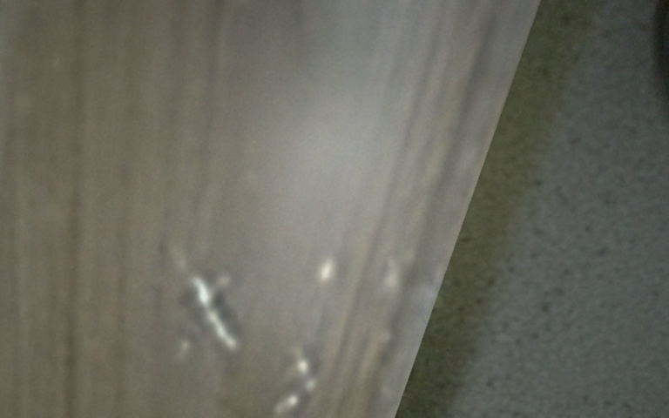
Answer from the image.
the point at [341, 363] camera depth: 19 cm
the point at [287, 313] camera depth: 19 cm
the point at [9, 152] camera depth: 18 cm
